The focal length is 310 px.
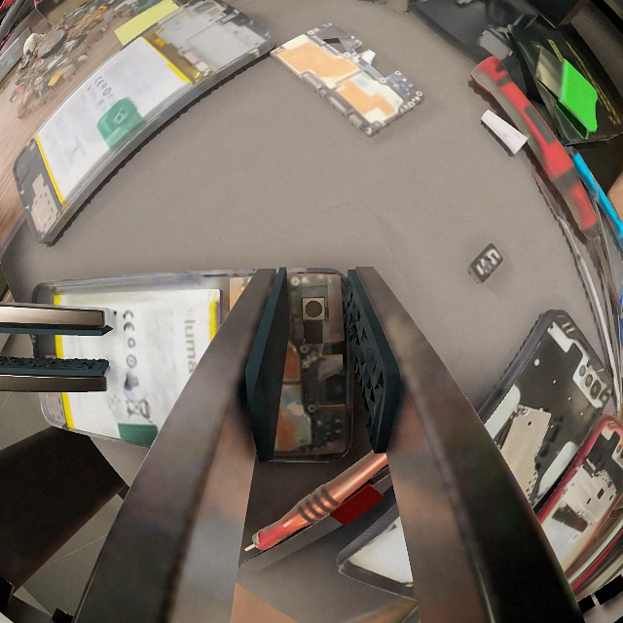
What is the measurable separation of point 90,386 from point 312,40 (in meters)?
0.176

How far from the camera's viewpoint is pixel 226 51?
0.346ft

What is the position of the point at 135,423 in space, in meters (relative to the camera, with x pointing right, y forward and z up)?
(-0.073, 0.109, -0.047)

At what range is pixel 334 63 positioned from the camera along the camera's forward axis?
0.107 meters

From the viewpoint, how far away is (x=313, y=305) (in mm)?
102

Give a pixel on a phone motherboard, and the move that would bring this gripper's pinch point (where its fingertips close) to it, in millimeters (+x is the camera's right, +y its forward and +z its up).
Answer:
(348, 75), offset (15, 14, 99)

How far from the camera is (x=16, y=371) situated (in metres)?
0.074

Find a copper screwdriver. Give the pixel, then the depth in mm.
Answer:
[332,492], 107 mm

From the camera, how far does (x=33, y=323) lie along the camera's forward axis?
0.254 feet

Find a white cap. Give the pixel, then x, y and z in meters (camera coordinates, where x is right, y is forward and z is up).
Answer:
(511, 138), at (0.089, 0.102, 0.077)

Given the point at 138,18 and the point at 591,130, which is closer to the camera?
the point at 591,130

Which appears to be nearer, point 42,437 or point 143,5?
point 143,5

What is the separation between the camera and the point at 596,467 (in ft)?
0.357

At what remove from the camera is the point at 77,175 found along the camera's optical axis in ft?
0.346

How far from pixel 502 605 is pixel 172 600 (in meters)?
0.024

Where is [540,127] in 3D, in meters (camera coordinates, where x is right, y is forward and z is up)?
(0.103, 0.094, 0.083)

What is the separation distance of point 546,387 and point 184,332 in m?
0.157

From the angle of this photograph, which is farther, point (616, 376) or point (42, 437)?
point (42, 437)

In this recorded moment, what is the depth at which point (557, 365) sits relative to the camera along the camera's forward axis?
111 millimetres

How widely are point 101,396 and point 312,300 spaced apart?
3.92 inches
